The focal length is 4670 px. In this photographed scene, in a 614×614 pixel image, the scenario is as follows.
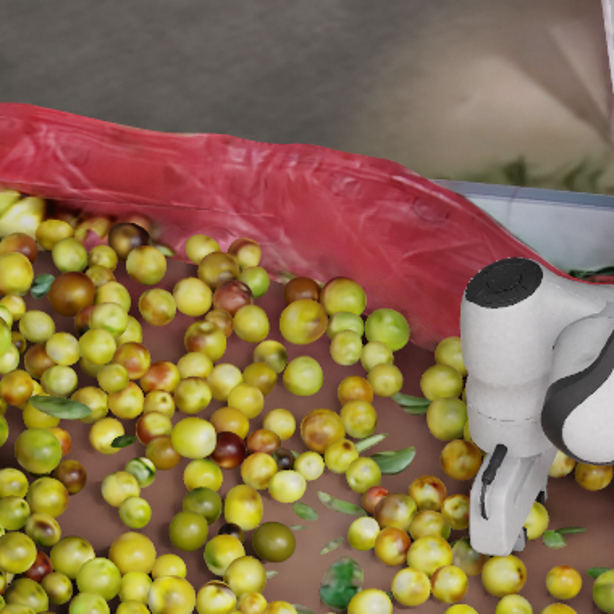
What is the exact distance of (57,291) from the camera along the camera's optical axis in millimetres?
4557

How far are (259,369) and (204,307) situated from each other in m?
0.125

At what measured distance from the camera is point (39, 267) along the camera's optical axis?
4639mm

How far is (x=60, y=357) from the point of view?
4470 millimetres

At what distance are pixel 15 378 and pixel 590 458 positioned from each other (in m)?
0.625

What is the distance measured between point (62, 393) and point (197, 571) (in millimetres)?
267

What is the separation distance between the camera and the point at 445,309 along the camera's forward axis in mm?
4491

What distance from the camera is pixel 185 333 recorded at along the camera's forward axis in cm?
456.1

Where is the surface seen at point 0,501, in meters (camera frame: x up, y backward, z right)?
(-0.180, -4.316, -0.284)

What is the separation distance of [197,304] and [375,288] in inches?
6.86

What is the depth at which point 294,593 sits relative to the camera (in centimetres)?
428.2

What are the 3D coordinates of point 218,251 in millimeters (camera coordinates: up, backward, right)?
(55, -4601, -87)

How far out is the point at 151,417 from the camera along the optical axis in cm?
441.7

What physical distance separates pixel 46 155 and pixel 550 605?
29.34 inches

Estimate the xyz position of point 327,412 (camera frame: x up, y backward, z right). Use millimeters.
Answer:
(-100, -4406, 19)

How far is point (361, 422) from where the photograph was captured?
14.491 ft

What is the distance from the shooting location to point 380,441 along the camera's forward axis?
4.439 m

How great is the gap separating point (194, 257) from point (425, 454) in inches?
13.86
